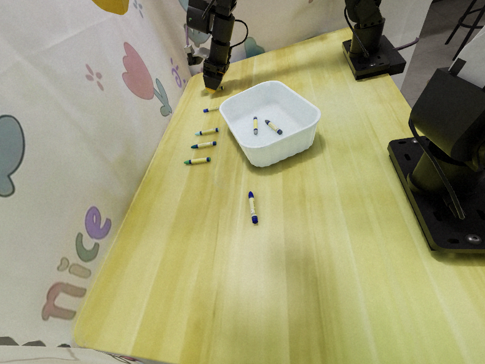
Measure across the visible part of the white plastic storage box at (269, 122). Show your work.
True size ≈ 16.6 cm
Edge pixels: (236, 139), (309, 102)
Size in the image = √((309 - 236)² + (139 - 102)²) = 82 px
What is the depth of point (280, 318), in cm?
27.1
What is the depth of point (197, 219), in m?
0.416
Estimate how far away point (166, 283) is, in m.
0.353
